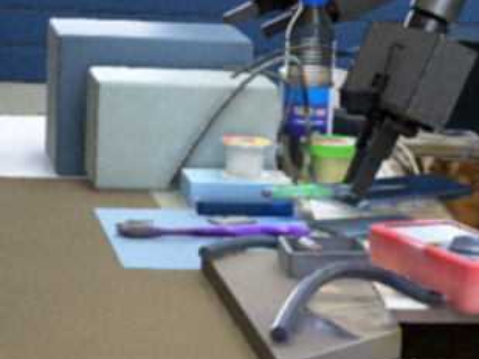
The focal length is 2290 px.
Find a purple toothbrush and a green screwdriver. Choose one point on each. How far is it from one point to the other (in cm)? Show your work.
Purple toothbrush: at (196, 231), depth ~ 212.9 cm
Green screwdriver: at (324, 191), depth ~ 220.3 cm
Difference across the image ~ 12.1 cm
Depth difference = 220.3 - 212.9 = 7.4 cm
Straight-line distance = sqrt(difference across the image**2 + depth difference**2) = sqrt(12.1**2 + 7.4**2) = 14.2 cm
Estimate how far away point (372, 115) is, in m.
2.225
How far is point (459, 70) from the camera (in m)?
2.166
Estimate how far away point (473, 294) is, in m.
1.904
